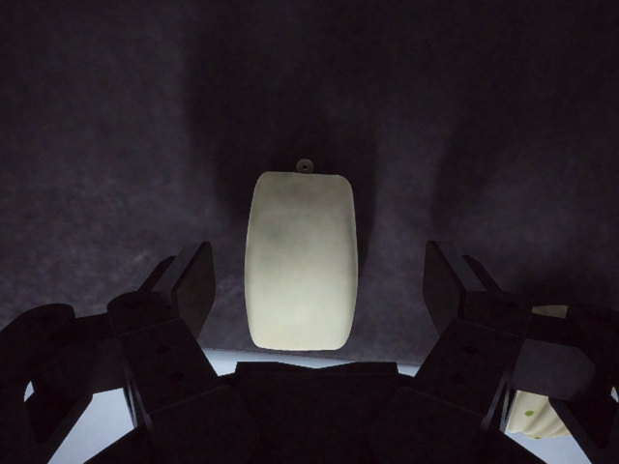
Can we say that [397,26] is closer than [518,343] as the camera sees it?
No

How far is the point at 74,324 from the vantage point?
105 millimetres

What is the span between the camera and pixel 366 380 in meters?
0.083

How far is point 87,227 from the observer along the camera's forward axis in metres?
0.181

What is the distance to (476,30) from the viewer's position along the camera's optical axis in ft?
0.505

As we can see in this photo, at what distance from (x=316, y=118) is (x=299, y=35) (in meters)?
0.028

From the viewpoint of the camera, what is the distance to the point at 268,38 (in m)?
0.156

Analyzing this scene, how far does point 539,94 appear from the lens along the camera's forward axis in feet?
0.526

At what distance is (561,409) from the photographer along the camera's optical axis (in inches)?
4.09

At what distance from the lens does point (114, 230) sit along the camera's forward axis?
7.13 inches

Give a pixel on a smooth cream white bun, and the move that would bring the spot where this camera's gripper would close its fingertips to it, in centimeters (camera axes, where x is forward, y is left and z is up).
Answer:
[295, 208], offset (-1.2, 0.7, 1.9)

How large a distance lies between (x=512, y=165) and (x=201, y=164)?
0.377ft

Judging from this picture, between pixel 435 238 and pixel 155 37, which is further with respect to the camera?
pixel 435 238

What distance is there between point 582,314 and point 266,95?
0.386 feet

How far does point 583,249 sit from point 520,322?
10.3cm

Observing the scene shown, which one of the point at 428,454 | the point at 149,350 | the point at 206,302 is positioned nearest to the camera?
the point at 428,454

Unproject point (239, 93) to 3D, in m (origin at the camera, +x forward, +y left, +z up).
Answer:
(0.162, 0.025, 0.049)

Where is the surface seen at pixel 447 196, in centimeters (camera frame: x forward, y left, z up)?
(17.4, -5.2, 1.3)
